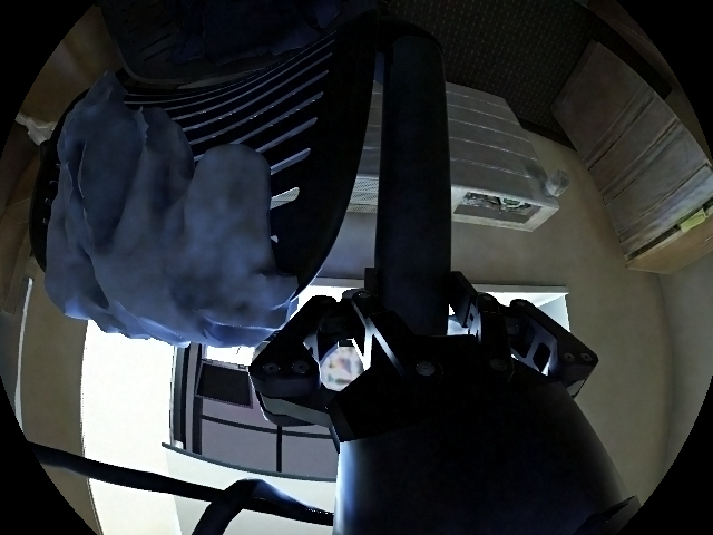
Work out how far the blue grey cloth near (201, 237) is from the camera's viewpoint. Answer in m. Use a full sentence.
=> The blue grey cloth near (201, 237) sits 0.146 m from the camera.
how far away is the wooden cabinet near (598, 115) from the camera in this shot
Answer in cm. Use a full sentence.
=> The camera sees the wooden cabinet near (598, 115) at a depth of 44.9 cm.
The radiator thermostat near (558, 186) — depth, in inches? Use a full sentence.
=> Looking through the camera, the radiator thermostat near (558, 186) is about 15.8 in away.
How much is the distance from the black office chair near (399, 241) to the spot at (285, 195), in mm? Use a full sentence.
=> Taking depth into account, the black office chair near (399, 241) and the spot at (285, 195) are 380 mm apart.
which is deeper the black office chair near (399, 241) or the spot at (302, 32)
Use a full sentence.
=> In this photo, of the black office chair near (399, 241) and the spot at (302, 32), the more distant one is the spot at (302, 32).
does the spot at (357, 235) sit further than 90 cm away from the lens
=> No
